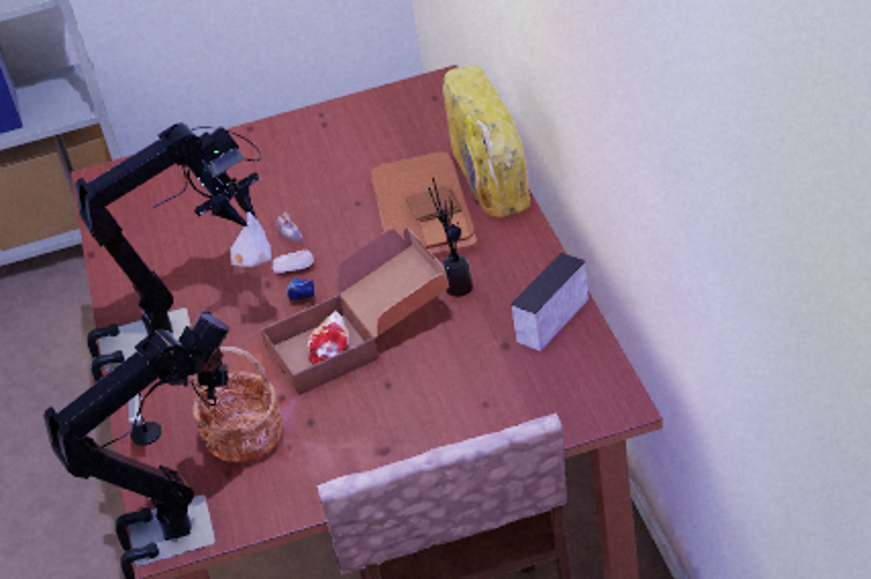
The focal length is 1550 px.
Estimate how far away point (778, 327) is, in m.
2.514
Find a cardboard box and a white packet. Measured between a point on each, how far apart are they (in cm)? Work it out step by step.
Cardboard box: pixel (415, 284), depth ≈ 343.8 cm
White packet: pixel (253, 253), depth ≈ 338.8 cm
Offset across the image ≈ 36.0 cm
Depth offset = 343.8 - 338.8 = 5.0 cm
Total distance = √(offset across the image² + depth offset²) = √(36.0² + 5.0²) = 36.3 cm
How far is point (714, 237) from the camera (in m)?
2.706
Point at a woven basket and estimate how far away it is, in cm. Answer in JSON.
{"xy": [255, 433], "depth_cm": 317.3}
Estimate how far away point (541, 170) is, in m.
3.965
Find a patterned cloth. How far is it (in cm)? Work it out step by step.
Pixel: (519, 455)
Opposite edges: (328, 529), (562, 459)
Size in the image = √((562 - 328)² + (529 - 459)²) = 244 px
True size ≈ 47.9 cm
Distance from the camera = focal length × true size / size in the image = 1550 × 47.9 / 244 = 304.3 cm
